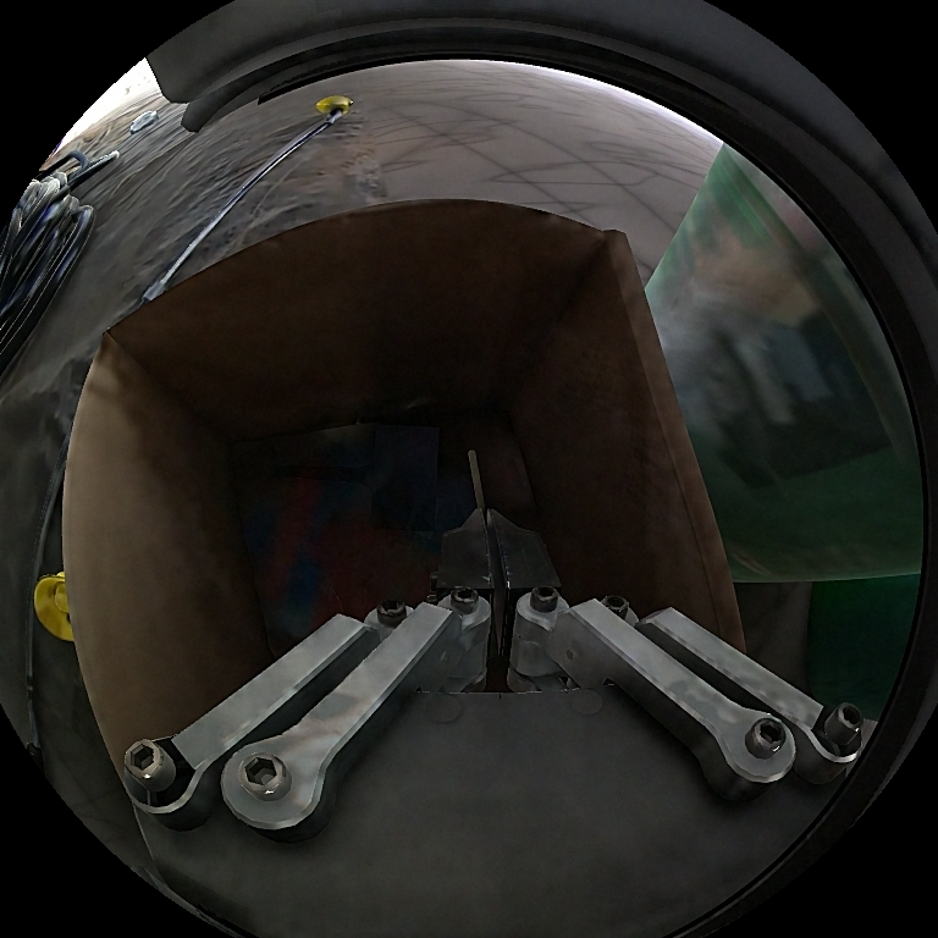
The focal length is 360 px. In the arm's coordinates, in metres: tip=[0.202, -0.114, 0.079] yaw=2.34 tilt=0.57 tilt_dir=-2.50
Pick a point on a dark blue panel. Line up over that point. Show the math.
Dark blue panel: at (399, 503)
Going straight down, the gripper lands at: (462, 536)
Gap right in the picture ≈ -0.038 m
Gap up in the picture ≈ 0.016 m
Picture right, in the arm's axes = (cos(yaw), sin(yaw)) = (cos(2.34), sin(2.34)) = (-0.696, 0.718)
Picture up, in the arm's axes = (-sin(yaw), cos(yaw)) = (-0.718, -0.696)
Move = gap right * picture right + gap up * picture up = -0.038 * (-0.696, 0.718) + 0.016 * (-0.718, -0.696) = (0.015, -0.038) m
New position = tip + move = (0.202, -0.114) + (0.015, -0.038) = (0.217, -0.152) m
Length of the move = sqrt(0.015^2 + (-0.038)^2) = 0.041 m
Lined up before the move (within 0.02 m)? 0.041 >= 0.02, so no
